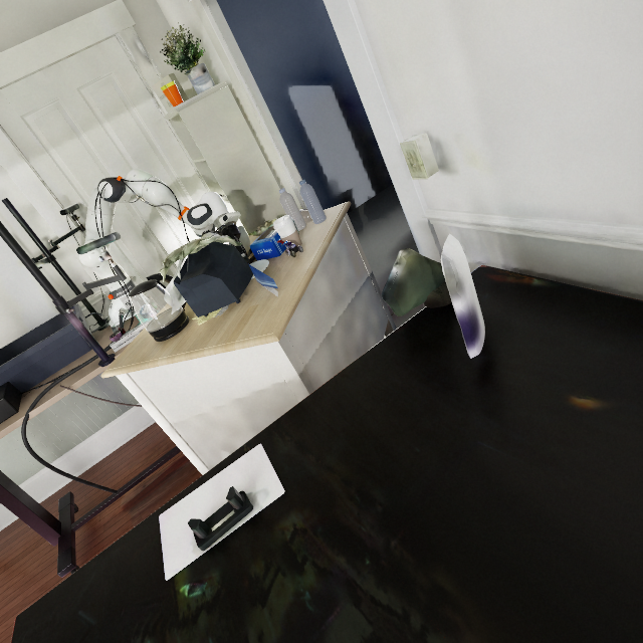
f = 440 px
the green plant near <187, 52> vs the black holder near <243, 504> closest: black holder
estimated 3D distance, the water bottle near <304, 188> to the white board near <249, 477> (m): 1.30
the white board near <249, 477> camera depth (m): 1.06
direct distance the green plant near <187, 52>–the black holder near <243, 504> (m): 2.18
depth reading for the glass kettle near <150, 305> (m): 1.60
